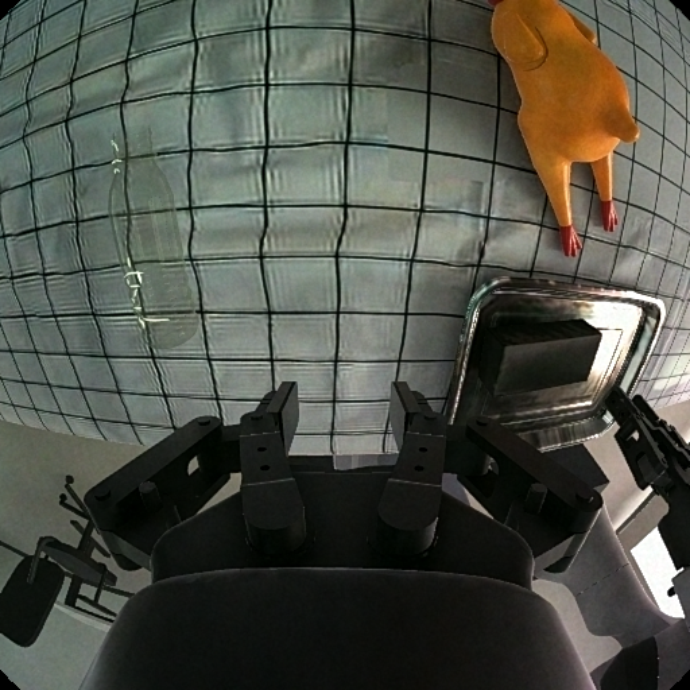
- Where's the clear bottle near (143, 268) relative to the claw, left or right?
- Left.
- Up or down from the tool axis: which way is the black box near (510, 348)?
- Up.
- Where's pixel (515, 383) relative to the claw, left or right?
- Right.
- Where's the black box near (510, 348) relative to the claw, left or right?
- Right.
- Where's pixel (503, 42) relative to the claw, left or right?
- Right.
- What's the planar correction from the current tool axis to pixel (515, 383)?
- Right: 12.9 centimeters, then down: 1.8 centimeters.
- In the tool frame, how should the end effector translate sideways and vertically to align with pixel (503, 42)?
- Right: 8.9 centimeters, then up: 20.2 centimeters.
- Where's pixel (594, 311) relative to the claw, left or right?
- Right.
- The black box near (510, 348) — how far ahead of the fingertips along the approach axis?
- 5.8 centimeters.
